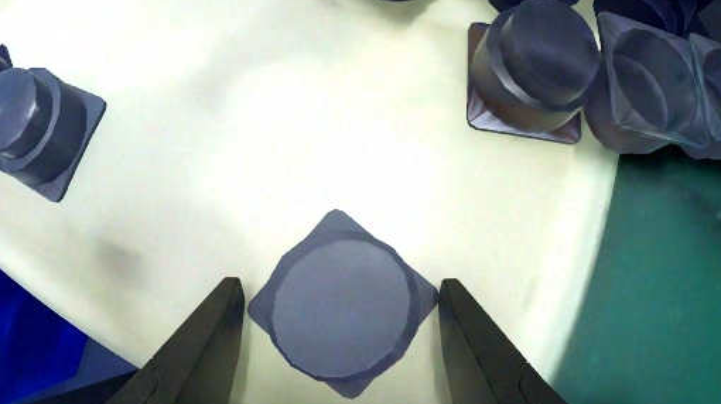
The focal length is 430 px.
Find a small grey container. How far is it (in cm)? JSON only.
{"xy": [368, 321], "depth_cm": 9.6}
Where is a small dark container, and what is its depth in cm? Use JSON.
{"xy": [519, 82], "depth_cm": 11.8}
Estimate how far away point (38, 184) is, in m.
0.130
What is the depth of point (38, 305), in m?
0.542
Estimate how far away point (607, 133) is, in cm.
12.5
